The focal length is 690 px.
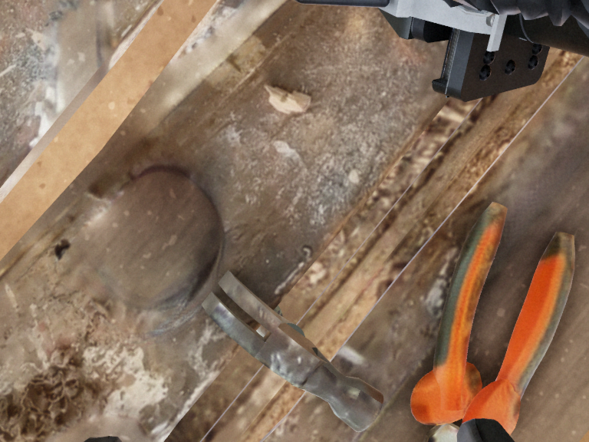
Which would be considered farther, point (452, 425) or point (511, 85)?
point (452, 425)

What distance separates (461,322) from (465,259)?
0.036m

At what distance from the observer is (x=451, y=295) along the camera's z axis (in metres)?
0.392

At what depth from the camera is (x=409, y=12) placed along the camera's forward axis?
0.644 feet

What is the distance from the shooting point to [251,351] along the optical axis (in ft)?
1.210

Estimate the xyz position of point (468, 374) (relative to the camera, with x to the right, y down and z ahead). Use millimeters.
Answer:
(99, 87, 391)

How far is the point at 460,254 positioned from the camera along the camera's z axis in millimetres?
397

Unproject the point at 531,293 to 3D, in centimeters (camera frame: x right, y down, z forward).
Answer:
(13.6, 4.2, 39.3)

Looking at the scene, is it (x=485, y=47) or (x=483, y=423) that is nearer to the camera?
(x=483, y=423)

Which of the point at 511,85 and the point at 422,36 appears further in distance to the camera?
the point at 511,85

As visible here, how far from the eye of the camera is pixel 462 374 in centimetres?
38.8

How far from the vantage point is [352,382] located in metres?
0.383

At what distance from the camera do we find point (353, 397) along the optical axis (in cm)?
37.8

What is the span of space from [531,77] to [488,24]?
63 mm

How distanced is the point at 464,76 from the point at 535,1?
169mm

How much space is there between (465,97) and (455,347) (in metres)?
0.177

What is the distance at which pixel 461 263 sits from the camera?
0.392 metres
